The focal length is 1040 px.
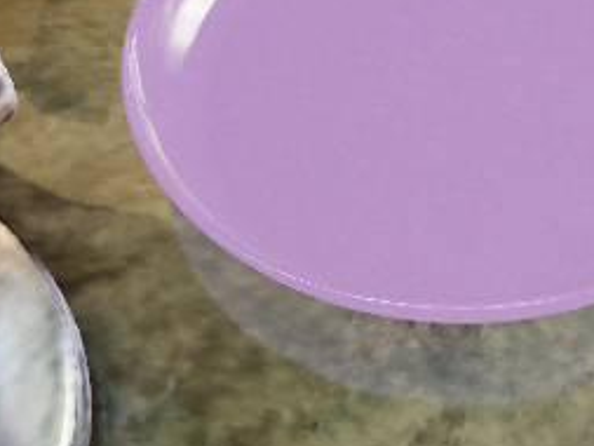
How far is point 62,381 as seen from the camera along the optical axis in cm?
23.9

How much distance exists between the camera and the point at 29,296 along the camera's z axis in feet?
0.83

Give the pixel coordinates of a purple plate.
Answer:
(463, 3)

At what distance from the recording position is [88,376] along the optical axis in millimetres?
252

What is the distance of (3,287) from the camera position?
0.843ft

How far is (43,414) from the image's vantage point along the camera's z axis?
0.23 m
